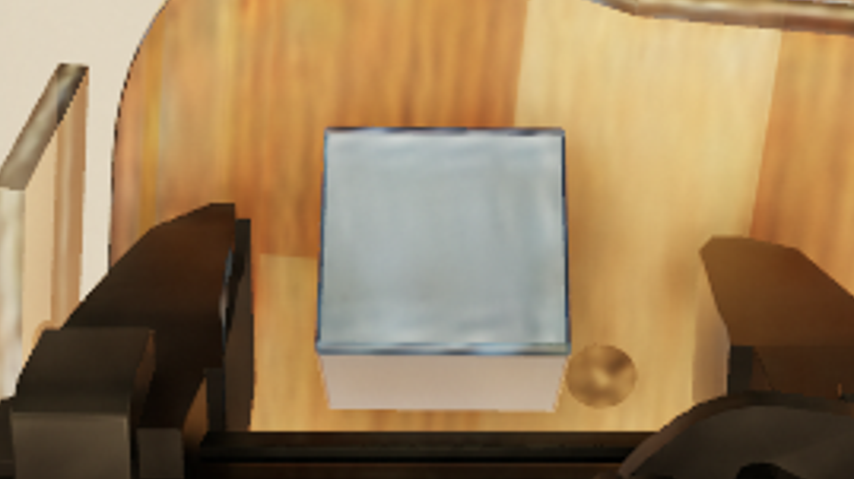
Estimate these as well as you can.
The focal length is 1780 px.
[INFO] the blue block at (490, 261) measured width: 2.9 centimetres
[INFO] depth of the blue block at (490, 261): 20.9 centimetres
